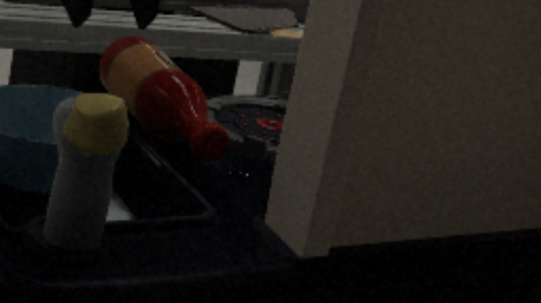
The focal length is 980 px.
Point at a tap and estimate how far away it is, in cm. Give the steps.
Pixel: (83, 204)
Opposite edges: (80, 249), (92, 93)
Apparent span = sqrt((92 - 80)^2 + (249 - 93)^2) = 156 px
Real span ≈ 5.3 cm
Distance = focal length * real span / apparent span = 980 * 5.3 / 156 = 33.3 cm
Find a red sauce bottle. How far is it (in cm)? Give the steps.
Pixel: (147, 77)
Opposite edges: (142, 125), (190, 76)
Apparent span = sqrt((190 - 142)^2 + (125 - 76)^2) = 69 px
Real span ≈ 3.2 cm
Distance = focal length * real span / apparent span = 980 * 3.2 / 69 = 45.4 cm
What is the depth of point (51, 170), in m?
0.409
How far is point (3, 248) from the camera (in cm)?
33.1
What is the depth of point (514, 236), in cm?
42.6
